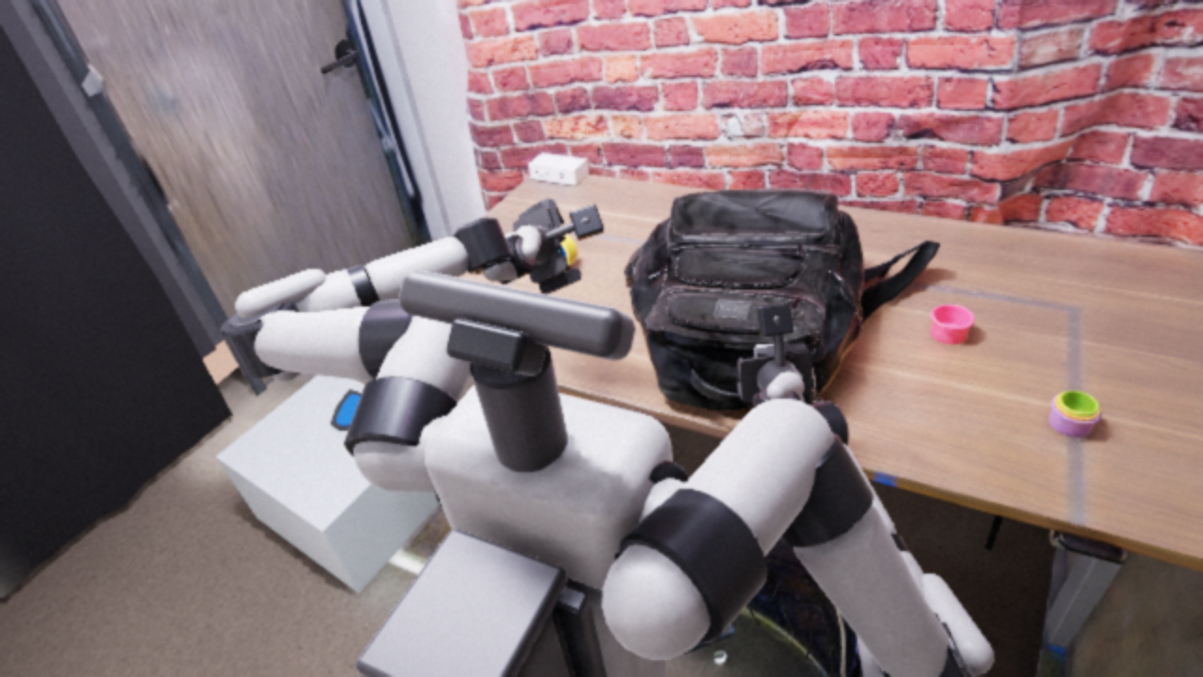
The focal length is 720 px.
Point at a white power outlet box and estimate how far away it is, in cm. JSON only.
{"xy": [564, 175], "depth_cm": 182.1}
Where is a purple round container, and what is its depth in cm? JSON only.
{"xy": [1055, 418], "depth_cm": 105.2}
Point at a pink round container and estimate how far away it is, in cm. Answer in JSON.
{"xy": [944, 322], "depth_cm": 126.7}
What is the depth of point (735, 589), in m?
0.50
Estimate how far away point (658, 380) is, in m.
1.18
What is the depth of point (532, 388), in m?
0.51
